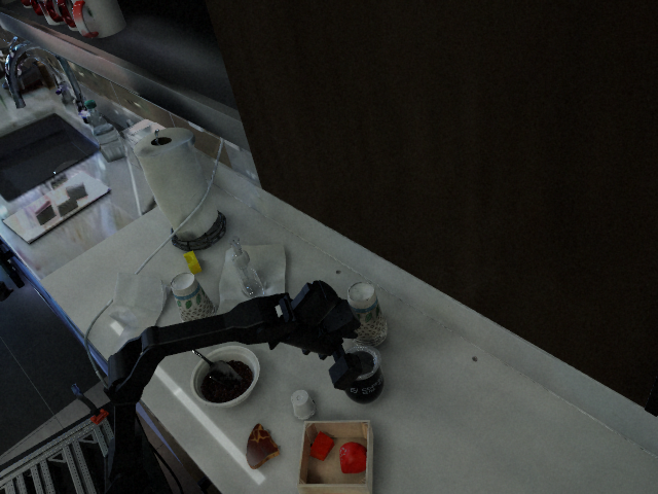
Query: Figure out whether the small white container located at (x=308, y=410) or the flat board located at (x=57, y=211) is nearer the camera.
Result: The small white container
Query: Can you tell if the white paper towel roll located at (x=172, y=195) is more than 0.69 m away from the camera?
Result: Yep
Query: Now determine: the serving utensil located at (x=229, y=378) or the surface at (x=270, y=285), which is farther from the camera?
Result: The surface at (x=270, y=285)
Query: The surface at (x=600, y=481) — depth in meters?
Result: 1.06 m
